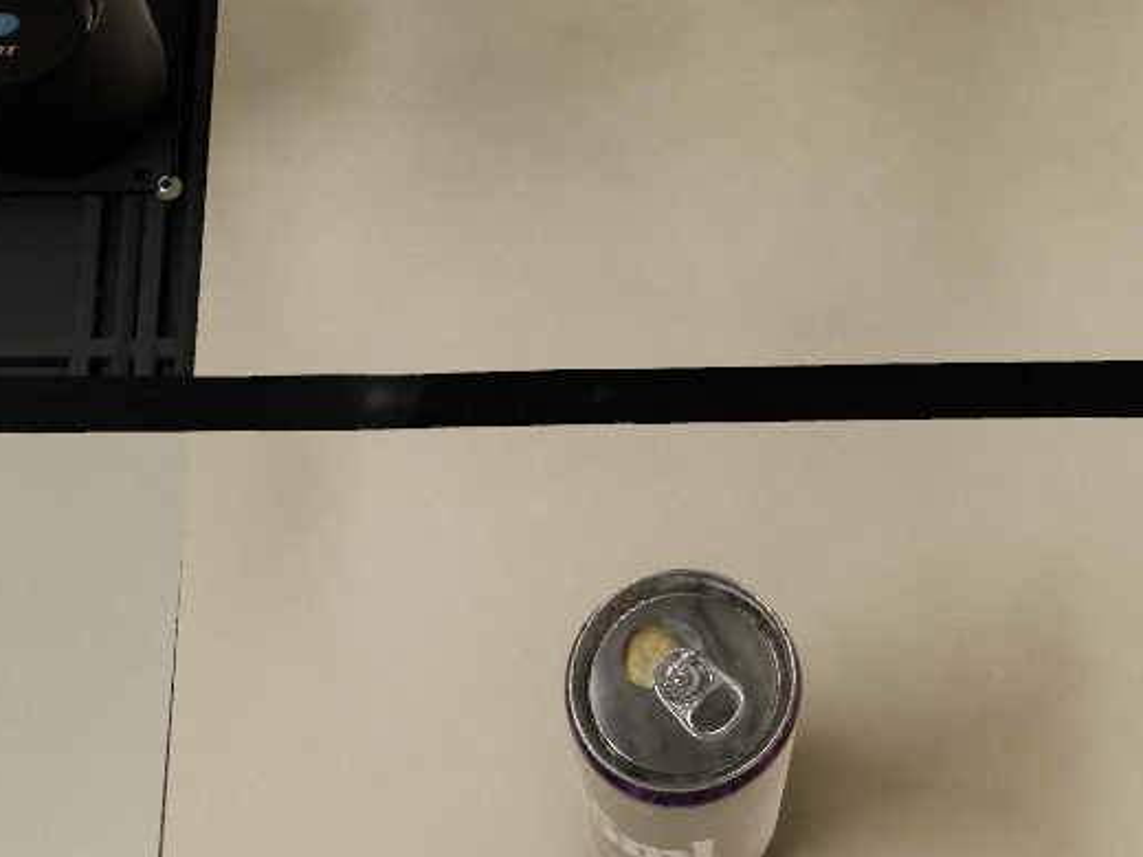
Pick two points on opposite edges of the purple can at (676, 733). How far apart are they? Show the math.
True size ≈ 5.3 cm
Opposite edges: (569, 733), (795, 733)
Size in the image = 795 - 569 = 226 px
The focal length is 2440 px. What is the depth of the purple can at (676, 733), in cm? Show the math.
Depth = focal length × true size / size in the image = 2440 × 5.3 / 226 = 57.2 cm
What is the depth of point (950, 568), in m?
0.74
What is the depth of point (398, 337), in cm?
76.7
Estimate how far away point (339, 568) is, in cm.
74.4
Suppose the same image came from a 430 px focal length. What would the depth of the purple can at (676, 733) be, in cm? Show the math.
Depth = focal length × true size / size in the image = 430 × 5.3 / 226 = 10.1 cm
